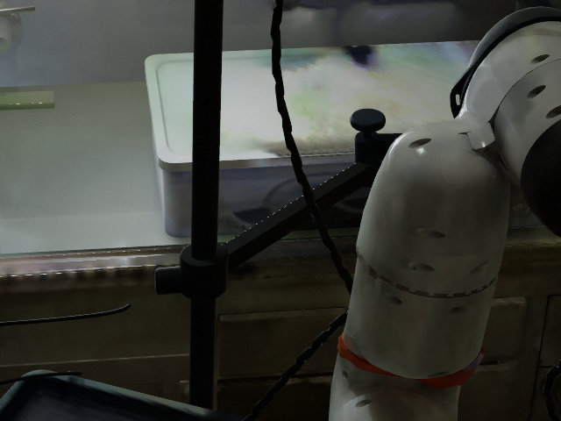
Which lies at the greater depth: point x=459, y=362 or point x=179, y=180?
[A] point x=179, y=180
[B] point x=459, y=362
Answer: A
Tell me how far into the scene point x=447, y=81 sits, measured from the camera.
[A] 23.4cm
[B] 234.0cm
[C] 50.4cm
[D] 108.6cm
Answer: B
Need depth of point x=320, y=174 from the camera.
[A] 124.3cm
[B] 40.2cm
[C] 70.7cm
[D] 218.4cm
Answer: D
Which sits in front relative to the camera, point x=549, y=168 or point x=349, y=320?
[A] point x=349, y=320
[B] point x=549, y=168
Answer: B
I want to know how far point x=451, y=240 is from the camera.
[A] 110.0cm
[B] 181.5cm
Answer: A
